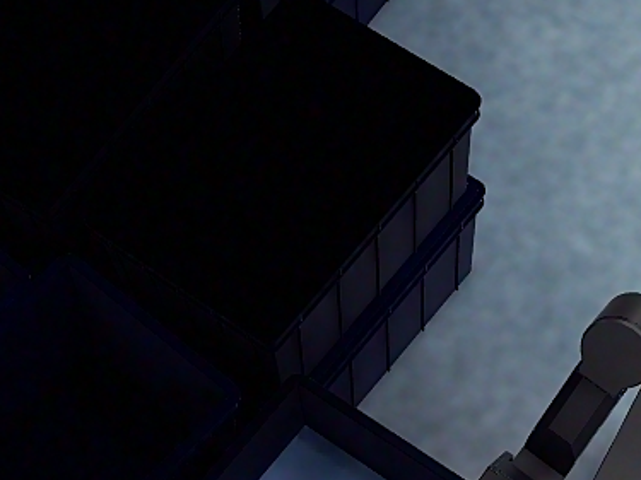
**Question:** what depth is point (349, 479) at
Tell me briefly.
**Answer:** I'd say 435 cm.

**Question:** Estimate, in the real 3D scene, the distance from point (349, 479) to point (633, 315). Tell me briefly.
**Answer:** About 81 cm apart.

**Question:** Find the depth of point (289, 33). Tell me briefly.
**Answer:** Its depth is about 468 cm.

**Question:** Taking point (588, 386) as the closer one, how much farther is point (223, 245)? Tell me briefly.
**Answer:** By about 65 cm.

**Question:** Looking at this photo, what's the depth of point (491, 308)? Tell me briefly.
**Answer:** Depth: 508 cm.

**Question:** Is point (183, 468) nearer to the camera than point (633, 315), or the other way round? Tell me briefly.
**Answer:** Point (633, 315) is the nearer one.

